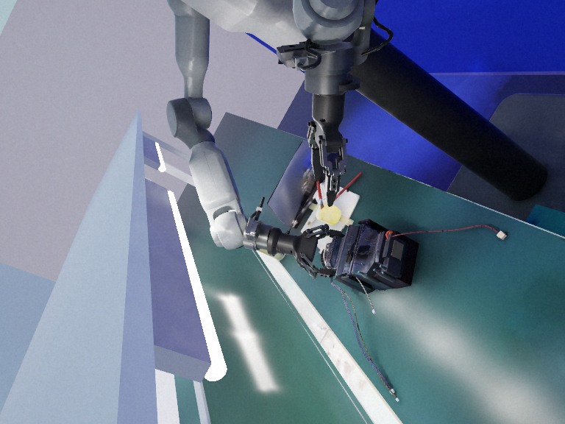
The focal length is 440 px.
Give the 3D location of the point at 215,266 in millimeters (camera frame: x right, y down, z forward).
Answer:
(-303, 246, 2001)

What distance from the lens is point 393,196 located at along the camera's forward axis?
1.09 meters

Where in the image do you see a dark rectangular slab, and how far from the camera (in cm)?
(290, 197), 152.8 cm

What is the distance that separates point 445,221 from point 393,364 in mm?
306

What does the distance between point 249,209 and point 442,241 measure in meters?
1.16

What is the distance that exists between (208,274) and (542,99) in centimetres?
147.7

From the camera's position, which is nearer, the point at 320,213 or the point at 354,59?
the point at 354,59

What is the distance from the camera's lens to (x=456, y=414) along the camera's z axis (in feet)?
2.29

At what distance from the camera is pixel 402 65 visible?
1002 mm

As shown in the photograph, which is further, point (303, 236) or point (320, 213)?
point (320, 213)

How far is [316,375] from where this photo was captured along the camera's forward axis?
1041 mm

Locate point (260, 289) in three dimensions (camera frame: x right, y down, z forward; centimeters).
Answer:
(-7.4, 26.5, 149.9)

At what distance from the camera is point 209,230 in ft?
7.71

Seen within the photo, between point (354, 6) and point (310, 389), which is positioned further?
point (310, 389)

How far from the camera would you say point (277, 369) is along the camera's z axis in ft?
3.92

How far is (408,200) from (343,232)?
237mm

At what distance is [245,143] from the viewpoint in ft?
8.19

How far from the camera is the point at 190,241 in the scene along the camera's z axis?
258.0 cm

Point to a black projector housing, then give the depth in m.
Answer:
[374, 244], 0.918 m
